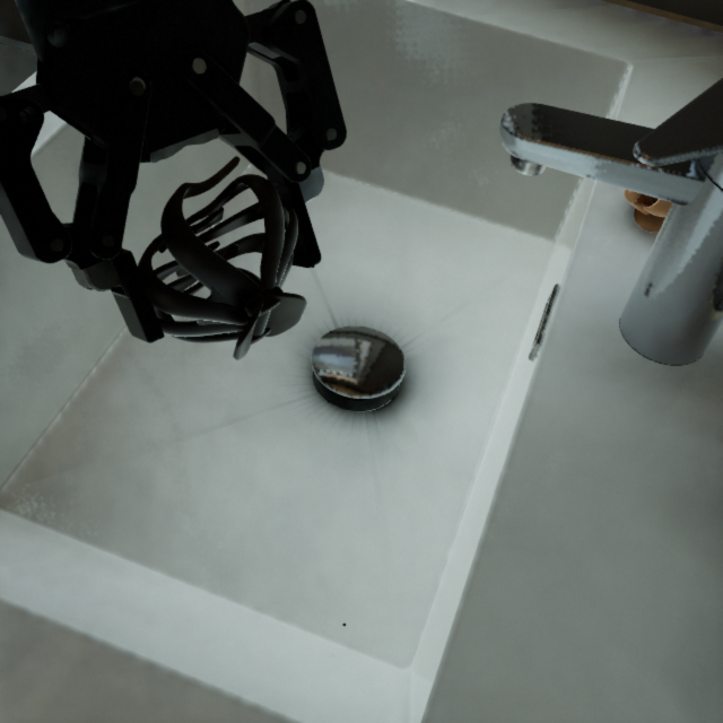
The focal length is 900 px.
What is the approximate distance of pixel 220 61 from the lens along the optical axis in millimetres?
345

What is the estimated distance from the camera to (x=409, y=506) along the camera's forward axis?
56.3 cm

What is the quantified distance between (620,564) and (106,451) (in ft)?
1.054

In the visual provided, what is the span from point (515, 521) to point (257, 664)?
134 mm

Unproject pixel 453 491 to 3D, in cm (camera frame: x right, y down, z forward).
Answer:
(5.8, 8.2, 57.1)

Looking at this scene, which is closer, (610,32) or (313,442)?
(313,442)

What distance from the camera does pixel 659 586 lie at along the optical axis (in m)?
0.404

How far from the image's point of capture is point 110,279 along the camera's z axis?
34.0cm

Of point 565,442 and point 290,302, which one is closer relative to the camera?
point 290,302

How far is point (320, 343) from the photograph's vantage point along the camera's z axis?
0.625 m

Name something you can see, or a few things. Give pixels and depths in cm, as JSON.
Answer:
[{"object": "black hair clip", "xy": [240, 306], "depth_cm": 35.5}]

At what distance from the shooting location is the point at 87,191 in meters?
0.346

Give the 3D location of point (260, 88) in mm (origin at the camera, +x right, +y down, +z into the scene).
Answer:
(-86, -231, 765)

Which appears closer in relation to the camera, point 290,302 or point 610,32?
point 290,302

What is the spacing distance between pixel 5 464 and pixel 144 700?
0.799ft

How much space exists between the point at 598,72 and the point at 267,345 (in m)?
0.334

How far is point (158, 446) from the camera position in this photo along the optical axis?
57.5 cm

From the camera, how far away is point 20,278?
1.805 ft
